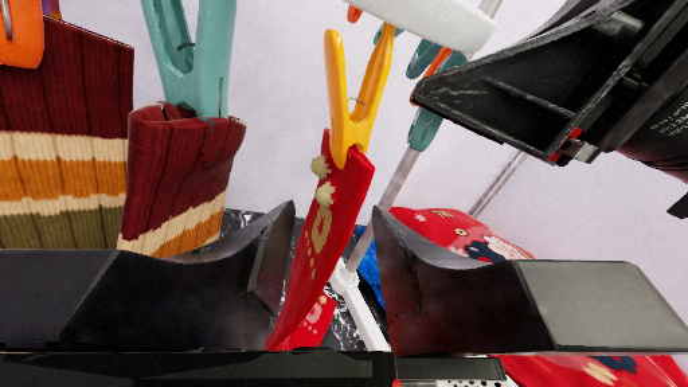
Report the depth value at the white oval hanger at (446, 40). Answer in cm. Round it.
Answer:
approx. 11 cm
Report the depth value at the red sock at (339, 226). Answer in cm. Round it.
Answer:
approx. 13 cm
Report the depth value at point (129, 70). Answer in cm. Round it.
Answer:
approx. 10 cm
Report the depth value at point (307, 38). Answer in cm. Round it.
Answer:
approx. 42 cm
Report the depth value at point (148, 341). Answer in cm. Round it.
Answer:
approx. 4 cm
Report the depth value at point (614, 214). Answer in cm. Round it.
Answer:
approx. 61 cm
